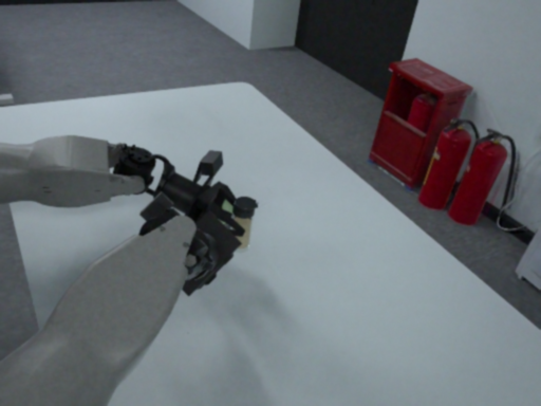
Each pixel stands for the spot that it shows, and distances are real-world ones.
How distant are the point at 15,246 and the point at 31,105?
2.988 ft

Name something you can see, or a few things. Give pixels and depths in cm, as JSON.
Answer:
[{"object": "seasoning shaker bottle", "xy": [246, 221], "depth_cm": 84.4}, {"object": "fire extinguisher", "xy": [490, 154], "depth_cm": 229.6}]

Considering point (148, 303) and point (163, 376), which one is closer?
point (148, 303)

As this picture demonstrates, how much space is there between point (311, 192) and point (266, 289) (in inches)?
13.05

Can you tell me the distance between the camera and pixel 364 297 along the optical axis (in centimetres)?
88.5

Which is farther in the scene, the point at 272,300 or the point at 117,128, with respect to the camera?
the point at 117,128

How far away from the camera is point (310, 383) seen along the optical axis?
0.729 meters

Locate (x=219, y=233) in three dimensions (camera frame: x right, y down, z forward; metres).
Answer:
(-0.071, 0.041, 0.685)

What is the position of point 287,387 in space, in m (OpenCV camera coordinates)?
(0.025, 0.267, 0.719)

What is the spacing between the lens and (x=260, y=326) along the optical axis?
0.806m

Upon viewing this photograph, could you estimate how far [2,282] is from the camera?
73.12 inches

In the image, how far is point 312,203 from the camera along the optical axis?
1.104 m

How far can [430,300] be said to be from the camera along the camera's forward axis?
898 mm

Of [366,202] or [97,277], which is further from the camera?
[366,202]

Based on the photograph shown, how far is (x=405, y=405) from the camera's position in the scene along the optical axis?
0.718 meters

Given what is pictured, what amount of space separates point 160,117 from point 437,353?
3.030 ft

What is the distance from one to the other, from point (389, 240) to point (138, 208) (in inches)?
20.46

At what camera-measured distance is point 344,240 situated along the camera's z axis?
1.011 meters
